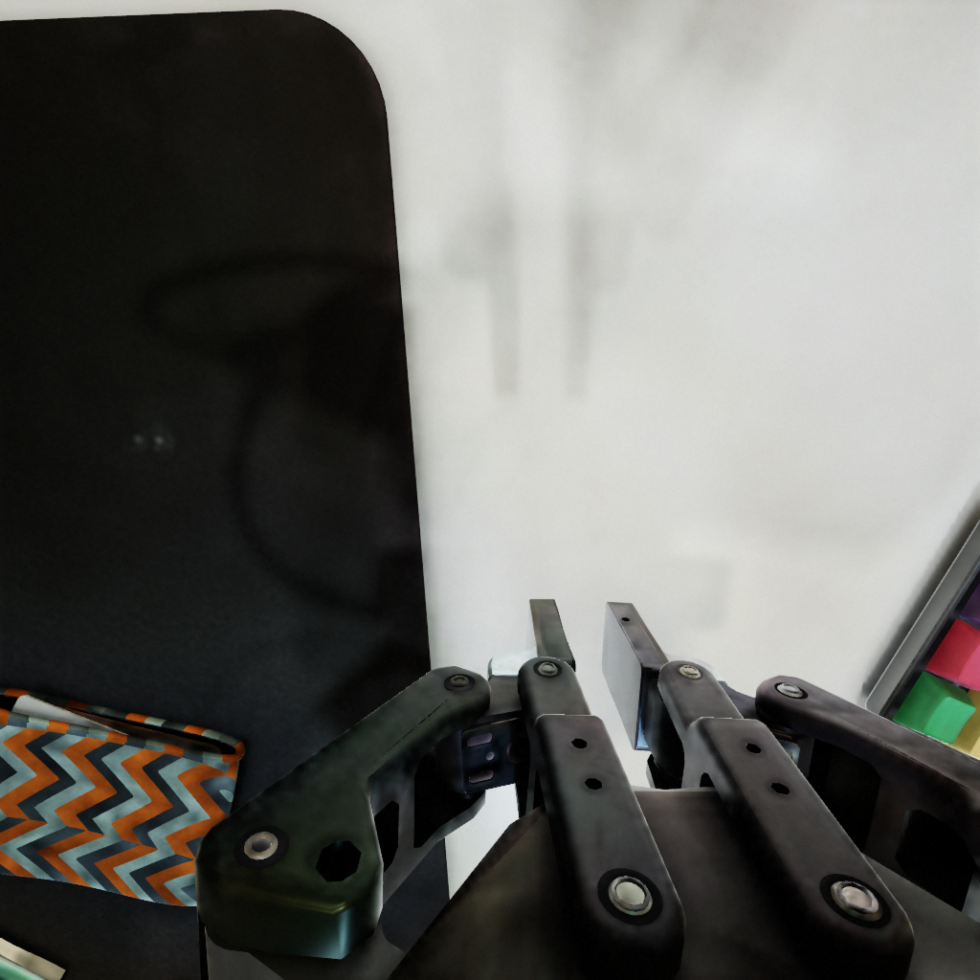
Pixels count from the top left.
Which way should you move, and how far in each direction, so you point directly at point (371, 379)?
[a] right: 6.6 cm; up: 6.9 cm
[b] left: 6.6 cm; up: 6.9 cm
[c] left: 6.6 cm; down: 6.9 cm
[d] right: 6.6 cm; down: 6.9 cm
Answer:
b
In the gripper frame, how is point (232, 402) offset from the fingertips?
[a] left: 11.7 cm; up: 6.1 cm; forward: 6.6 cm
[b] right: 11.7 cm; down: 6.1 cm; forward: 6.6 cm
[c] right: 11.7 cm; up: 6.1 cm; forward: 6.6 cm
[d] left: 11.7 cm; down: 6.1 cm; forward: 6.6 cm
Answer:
a
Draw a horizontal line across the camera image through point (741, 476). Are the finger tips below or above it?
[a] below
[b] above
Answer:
a
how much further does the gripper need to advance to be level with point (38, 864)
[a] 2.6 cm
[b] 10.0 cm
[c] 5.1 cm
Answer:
c
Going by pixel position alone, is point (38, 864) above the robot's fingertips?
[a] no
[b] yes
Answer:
a
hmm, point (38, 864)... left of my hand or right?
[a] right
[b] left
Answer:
b
